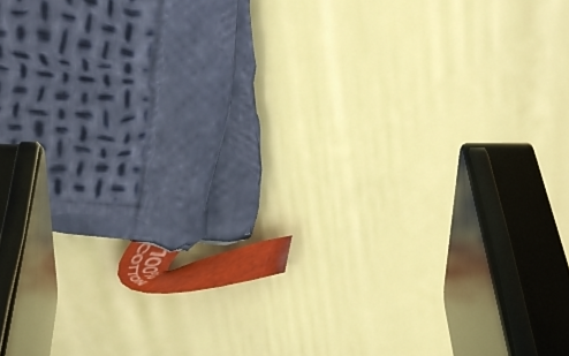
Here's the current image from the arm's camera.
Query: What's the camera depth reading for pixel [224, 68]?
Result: around 27.3 cm
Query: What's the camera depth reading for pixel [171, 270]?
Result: around 30.8 cm
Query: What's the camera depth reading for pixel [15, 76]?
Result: around 27.2 cm
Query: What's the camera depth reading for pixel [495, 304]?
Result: around 12.3 cm
